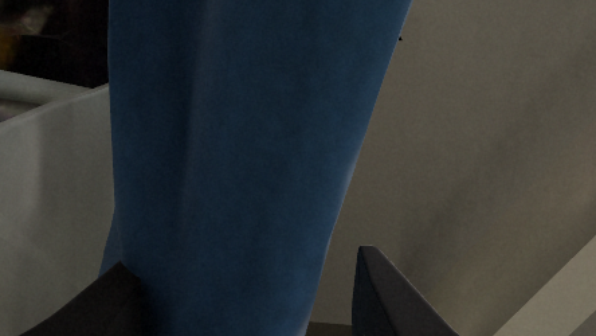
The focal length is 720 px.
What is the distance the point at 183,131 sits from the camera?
90 millimetres

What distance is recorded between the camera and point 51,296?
1.11 meters

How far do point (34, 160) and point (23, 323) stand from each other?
0.23 metres

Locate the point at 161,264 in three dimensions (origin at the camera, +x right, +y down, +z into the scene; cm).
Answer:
(-1.7, 1.2, 9.1)

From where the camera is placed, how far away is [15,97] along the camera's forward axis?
1.40 m

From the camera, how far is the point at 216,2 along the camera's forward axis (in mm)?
74

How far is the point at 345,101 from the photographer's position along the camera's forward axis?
0.07 m

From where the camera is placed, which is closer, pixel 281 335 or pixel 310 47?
pixel 310 47

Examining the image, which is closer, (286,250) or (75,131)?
(286,250)

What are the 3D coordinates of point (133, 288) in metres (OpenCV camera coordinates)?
(-0.021, 0.015, 0.092)

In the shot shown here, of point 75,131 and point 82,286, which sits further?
point 82,286

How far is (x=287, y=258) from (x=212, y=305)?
0.01 meters

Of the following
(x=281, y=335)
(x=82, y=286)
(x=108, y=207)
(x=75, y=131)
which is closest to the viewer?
(x=281, y=335)

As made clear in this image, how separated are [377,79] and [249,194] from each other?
0.02 meters

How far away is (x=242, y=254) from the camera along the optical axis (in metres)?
0.08

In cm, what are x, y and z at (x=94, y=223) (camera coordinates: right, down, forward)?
(-36.7, 10.0, 130.1)

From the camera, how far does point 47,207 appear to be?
1.07 m

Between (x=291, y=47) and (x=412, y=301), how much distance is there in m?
0.04

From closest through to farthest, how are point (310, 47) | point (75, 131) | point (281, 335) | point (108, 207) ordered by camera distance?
point (310, 47)
point (281, 335)
point (75, 131)
point (108, 207)

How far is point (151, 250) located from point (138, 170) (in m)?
0.01

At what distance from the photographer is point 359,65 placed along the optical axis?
0.07 m

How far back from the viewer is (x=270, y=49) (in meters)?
0.07

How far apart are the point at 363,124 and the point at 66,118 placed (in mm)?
1112
